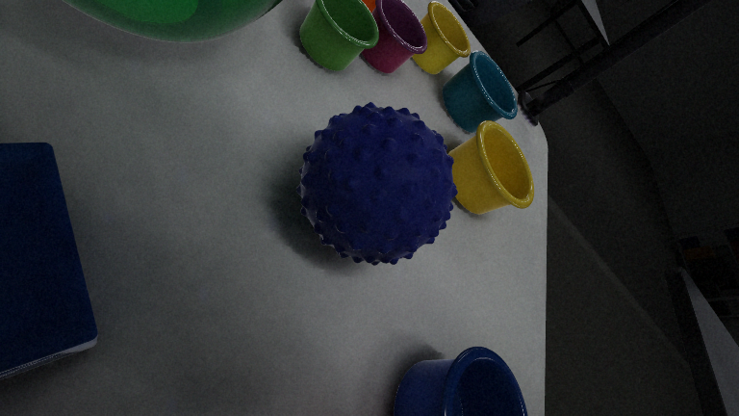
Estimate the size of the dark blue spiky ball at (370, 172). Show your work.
Actual span ~ 7.6 cm
Opposite edges: (333, 115), (418, 247)
Span in pixels = sqrt((418 - 333)**2 + (247 - 115)**2) = 157 px
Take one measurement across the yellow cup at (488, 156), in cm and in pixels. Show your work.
Actual span ~ 7.9 cm
Opposite edges: (483, 121), (497, 208)
Span in pixels = sqrt((497 - 483)**2 + (208 - 121)**2) = 88 px
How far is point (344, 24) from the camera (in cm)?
25.6
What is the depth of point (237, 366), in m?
0.143
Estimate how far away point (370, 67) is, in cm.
28.6
